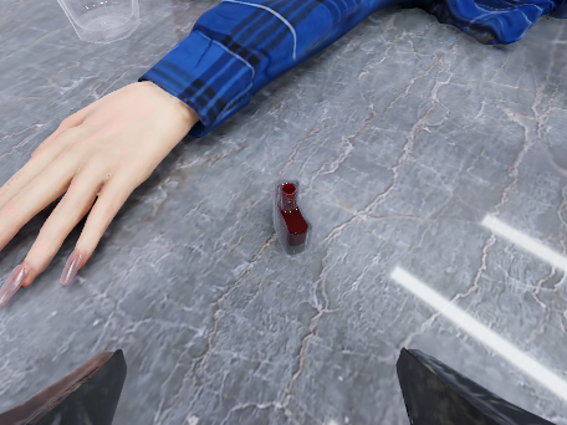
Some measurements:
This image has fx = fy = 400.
Query: What's the depth to pixel 448,220?
a: 16.8 cm
b: 10.7 cm
c: 26.4 cm
Result: c
Query: I want to know how far the dark red nail polish bottle @ 287,216 is from the camera.
a: 35.4 cm
b: 54.7 cm
c: 22.9 cm
Result: c
Query: In this picture, how far from the camera is pixel 276,343?
a: 12.7 cm
b: 21.4 cm
c: 7.6 cm
Result: b
Query: How far back from the lens is pixel 566,183?
a: 60.5 cm
b: 28.7 cm
c: 127.7 cm
Result: b
Query: What's the depth to pixel 440,369?
a: 5.7 cm
b: 10.6 cm
Result: b
Query: Pixel 458,389 or pixel 66,333, which one's closer?
a: pixel 66,333
b: pixel 458,389
Result: b
